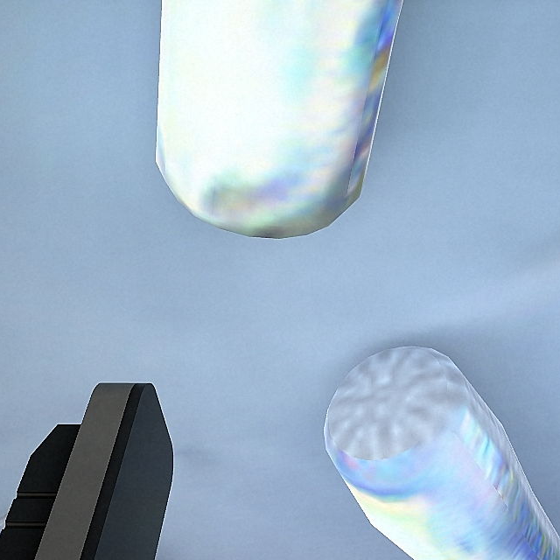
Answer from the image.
Under 0.059 metres from my fingertips to point (491, 413)?
[a] No
[b] Yes
Answer: [a] No
Under 0.23 metres from my fingertips to the loose white cob seen at (430, 434)?
[a] Yes
[b] No
Answer: [a] Yes
Under 0.14 metres from my fingertips to point (436, 425)?
[a] No
[b] Yes
Answer: [b] Yes
Under 0.039 metres from my fingertips to point (295, 201)?
[a] No
[b] Yes
Answer: [a] No
